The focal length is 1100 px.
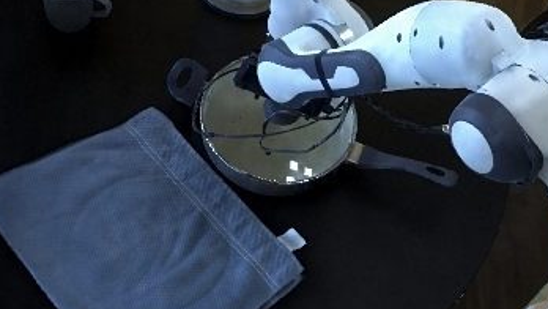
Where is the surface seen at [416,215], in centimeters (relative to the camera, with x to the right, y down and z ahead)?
(24.8, 10.6, 191.8)

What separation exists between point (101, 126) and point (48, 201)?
0.555 feet

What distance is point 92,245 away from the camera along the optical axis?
1817 millimetres

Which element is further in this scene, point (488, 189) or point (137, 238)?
point (488, 189)

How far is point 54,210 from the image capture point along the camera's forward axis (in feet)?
6.045

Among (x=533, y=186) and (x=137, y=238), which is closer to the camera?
(x=137, y=238)

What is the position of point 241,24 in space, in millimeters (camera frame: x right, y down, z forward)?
(-61, -245, 2090)

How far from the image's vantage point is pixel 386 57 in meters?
1.380

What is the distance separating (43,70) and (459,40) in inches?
37.19

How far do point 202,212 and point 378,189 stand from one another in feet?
1.019

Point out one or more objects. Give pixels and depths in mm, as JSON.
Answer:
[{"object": "pan", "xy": [356, 160], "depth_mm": 1894}, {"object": "blue towel", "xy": [131, 262], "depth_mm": 1812}, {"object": "mug", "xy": [70, 7], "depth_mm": 1954}]

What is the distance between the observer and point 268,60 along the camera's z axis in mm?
1536

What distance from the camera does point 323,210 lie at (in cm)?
190.4

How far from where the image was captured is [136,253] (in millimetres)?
1821

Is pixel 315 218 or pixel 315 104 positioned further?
pixel 315 218

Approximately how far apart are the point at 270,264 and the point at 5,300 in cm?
41.3

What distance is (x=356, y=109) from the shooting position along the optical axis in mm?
2019

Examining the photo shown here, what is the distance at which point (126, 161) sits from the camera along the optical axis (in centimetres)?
190.3
